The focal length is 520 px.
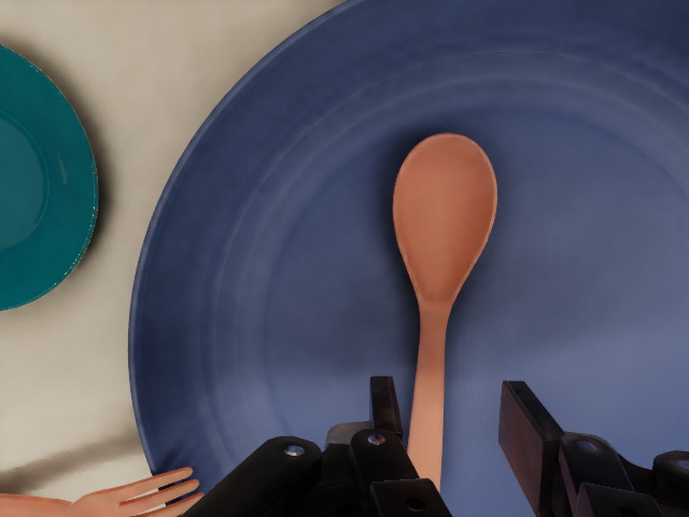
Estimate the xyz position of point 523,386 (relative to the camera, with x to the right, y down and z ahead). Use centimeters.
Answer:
(5.4, 3.9, 15.7)

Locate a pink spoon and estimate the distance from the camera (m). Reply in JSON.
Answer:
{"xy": [443, 167], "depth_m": 0.173}

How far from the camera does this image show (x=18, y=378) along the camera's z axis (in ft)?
0.69

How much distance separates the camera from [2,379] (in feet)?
0.69

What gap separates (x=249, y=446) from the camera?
202mm

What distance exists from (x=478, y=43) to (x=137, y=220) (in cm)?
13.8

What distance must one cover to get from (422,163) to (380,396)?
2.99 inches

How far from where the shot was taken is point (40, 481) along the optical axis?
0.22 meters

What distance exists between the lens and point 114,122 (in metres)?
0.19

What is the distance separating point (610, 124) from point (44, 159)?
0.20 metres

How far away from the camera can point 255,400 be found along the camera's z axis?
0.657 feet

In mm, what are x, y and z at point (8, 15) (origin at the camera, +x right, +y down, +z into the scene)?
(-120, -87, 185)

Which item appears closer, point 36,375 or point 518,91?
point 518,91

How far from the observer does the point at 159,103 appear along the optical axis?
19.0 centimetres

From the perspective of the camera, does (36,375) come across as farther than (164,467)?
Yes

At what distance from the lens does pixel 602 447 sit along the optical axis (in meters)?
0.12

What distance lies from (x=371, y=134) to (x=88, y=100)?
0.10 meters
